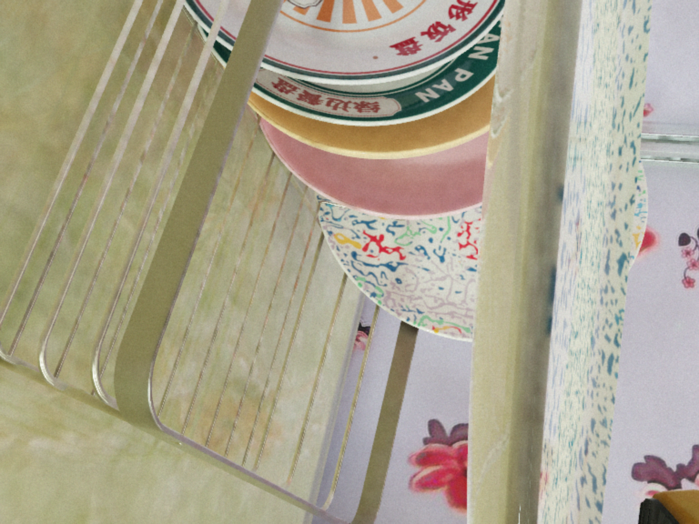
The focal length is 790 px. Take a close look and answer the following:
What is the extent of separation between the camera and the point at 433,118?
432mm

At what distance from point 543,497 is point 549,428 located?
15mm

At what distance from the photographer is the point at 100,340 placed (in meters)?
0.274

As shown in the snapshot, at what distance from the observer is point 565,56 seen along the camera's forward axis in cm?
6.3

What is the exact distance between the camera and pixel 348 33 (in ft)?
1.278

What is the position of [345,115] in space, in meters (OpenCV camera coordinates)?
(-0.002, -0.073, 0.393)

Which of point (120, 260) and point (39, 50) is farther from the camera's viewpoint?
point (120, 260)

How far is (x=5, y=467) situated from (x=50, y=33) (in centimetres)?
19.7

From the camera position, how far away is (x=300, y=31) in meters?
0.388

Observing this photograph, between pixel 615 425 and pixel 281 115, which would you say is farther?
pixel 615 425

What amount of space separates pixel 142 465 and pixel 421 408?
38.3 centimetres

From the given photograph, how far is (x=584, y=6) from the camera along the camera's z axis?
0.154 metres

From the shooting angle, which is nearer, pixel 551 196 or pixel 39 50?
pixel 551 196

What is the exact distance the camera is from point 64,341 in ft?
1.260

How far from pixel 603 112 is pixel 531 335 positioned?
18.2cm

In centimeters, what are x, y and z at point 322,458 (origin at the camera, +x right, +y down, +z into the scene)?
(-2.5, 18.6, 74.5)

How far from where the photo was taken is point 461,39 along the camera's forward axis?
14.85 inches
